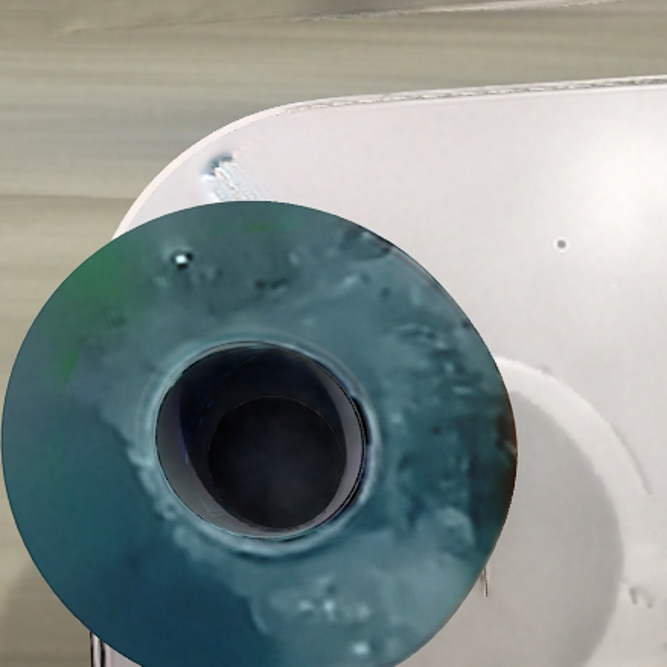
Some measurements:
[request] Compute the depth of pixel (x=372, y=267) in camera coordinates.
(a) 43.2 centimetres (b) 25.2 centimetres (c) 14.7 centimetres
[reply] (c)
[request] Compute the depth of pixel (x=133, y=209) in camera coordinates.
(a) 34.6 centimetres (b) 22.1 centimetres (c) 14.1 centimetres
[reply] (b)
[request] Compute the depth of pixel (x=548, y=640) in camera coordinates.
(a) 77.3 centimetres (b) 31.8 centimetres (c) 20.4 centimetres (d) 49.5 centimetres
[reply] (c)
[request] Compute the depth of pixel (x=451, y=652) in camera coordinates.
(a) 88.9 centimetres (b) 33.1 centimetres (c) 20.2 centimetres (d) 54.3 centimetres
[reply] (c)
